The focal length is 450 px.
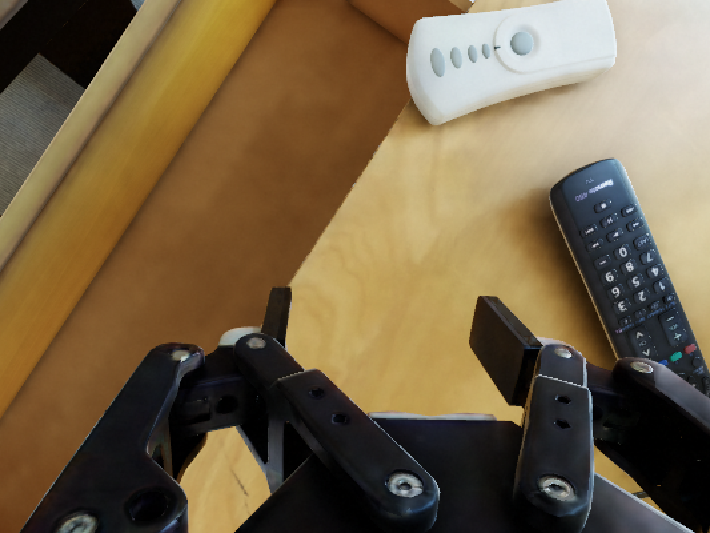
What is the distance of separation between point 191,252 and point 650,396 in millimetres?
461

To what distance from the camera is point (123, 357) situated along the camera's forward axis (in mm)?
487

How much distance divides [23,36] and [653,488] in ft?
1.574

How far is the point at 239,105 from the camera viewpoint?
1.625ft

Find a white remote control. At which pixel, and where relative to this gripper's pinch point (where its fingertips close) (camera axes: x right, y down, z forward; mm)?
(546, 47), offset (105, -148, 101)

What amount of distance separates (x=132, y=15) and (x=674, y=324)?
55.4 centimetres

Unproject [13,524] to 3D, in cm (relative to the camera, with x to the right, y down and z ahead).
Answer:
(-38.0, 28.7, 47.8)

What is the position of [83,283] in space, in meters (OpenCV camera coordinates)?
(-0.291, 0.018, 0.463)

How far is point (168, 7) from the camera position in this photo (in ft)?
1.055

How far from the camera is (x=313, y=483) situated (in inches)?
3.11

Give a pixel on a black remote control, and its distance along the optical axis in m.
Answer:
(636, 305), 0.295 m

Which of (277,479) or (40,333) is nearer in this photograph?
(277,479)

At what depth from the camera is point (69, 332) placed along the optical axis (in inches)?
18.87

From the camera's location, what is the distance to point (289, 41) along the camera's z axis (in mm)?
500

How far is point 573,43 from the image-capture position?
0.278 meters

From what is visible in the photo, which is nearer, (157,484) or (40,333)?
(157,484)

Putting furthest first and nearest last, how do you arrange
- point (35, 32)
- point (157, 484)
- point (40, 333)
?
1. point (40, 333)
2. point (35, 32)
3. point (157, 484)

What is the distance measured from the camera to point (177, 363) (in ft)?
0.335

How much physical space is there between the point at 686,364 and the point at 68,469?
350mm
